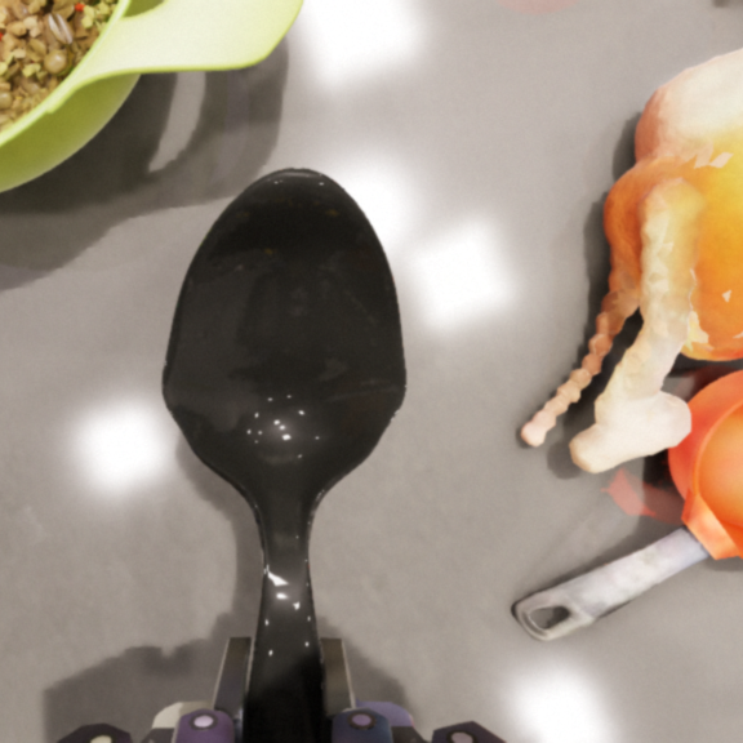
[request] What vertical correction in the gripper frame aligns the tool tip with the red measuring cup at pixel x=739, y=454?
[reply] 4.4cm up.
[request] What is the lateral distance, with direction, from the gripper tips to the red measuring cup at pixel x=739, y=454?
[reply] 17.7cm to the right.
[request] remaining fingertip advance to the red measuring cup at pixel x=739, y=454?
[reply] Approx. 8.5cm.
